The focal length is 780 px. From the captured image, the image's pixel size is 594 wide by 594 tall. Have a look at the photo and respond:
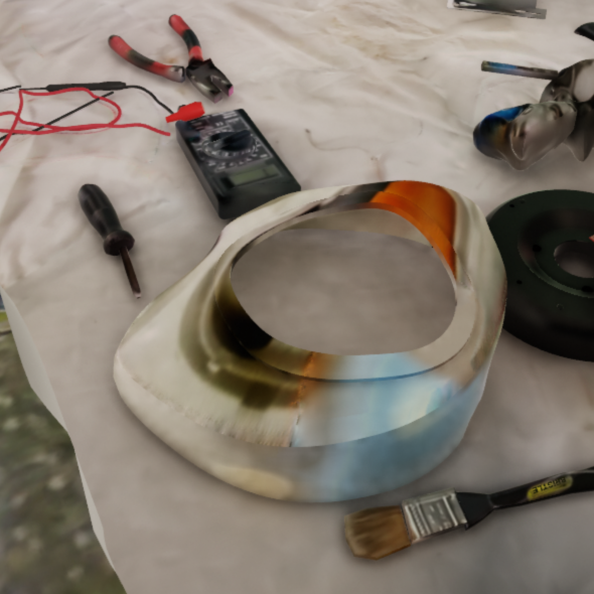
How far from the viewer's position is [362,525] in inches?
17.82

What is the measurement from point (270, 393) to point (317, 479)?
5.6 centimetres

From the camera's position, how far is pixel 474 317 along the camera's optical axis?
1.576 feet

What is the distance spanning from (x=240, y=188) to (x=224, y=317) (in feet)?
0.524

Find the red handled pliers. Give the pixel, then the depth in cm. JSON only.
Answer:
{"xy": [204, 72], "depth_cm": 78.4}

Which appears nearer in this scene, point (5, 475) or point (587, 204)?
point (587, 204)

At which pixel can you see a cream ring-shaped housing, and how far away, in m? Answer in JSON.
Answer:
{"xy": [238, 435], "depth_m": 0.445}

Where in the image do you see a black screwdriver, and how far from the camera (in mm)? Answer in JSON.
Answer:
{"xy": [111, 228], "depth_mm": 615}

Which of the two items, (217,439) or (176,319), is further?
(176,319)

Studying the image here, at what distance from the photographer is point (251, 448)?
44.2 cm

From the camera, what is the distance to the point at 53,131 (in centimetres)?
69.7

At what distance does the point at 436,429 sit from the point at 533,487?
0.249 feet

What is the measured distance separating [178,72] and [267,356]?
0.417 metres

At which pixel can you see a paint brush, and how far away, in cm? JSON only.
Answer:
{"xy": [375, 537], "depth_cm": 44.8}

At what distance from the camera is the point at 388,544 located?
445 millimetres

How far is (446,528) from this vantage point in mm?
452

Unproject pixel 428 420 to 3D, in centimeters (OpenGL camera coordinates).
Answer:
(7.4, -6.9, -44.1)

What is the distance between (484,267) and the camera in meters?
0.509

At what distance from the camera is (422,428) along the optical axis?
441 millimetres

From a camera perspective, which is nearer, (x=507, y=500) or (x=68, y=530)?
(x=507, y=500)

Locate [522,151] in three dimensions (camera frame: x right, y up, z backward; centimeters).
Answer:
(18.7, 12.1, -64.9)
